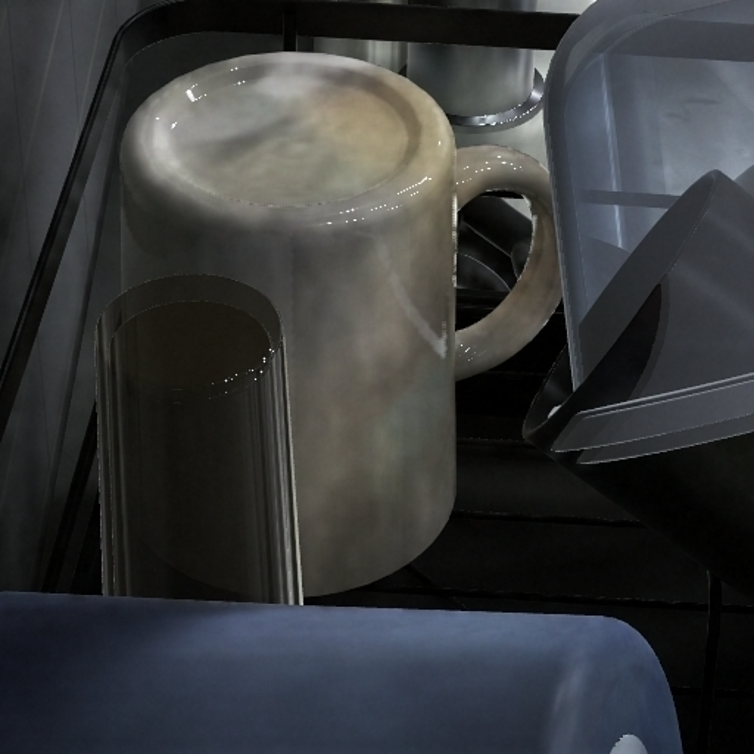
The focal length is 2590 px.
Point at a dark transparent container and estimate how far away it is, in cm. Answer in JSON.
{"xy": [158, 436], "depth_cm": 48.6}
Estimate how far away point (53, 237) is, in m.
0.563
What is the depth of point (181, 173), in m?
0.548
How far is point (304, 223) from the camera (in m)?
0.532
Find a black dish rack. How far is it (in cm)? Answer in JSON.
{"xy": [499, 28], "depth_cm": 64.1}
